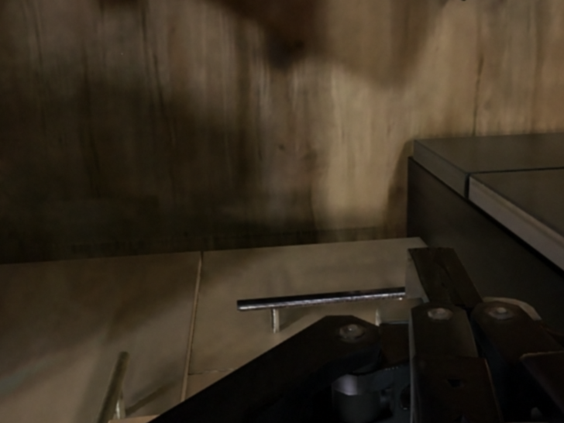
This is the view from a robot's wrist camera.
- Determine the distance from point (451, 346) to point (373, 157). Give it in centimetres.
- 84.2cm
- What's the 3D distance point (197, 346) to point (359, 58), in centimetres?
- 49.8cm
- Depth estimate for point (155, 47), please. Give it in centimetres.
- 86.8cm
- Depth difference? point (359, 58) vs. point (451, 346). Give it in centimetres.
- 78.3cm
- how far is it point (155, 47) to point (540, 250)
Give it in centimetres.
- 59.7cm
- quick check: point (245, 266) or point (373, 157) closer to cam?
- Point (245, 266)
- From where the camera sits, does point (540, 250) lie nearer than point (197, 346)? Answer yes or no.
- Yes
